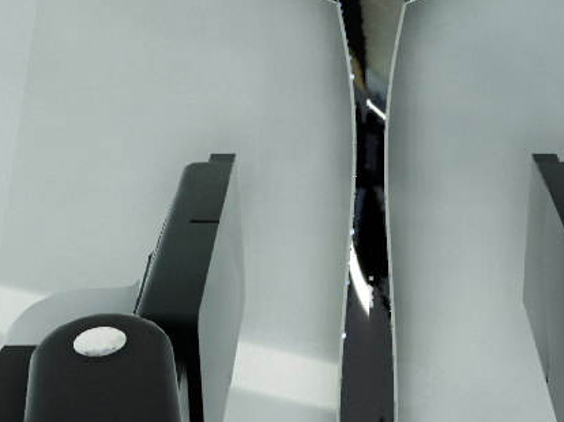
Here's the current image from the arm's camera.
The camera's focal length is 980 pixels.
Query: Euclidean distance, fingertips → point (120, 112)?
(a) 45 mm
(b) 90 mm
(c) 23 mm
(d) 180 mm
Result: (a) 45 mm
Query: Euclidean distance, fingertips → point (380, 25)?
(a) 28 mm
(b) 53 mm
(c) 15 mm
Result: (a) 28 mm
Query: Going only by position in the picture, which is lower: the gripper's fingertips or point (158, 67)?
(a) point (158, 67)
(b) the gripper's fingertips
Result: (b) the gripper's fingertips
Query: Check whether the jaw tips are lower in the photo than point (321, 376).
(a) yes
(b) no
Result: (b) no
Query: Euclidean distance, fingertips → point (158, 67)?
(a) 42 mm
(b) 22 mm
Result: (a) 42 mm
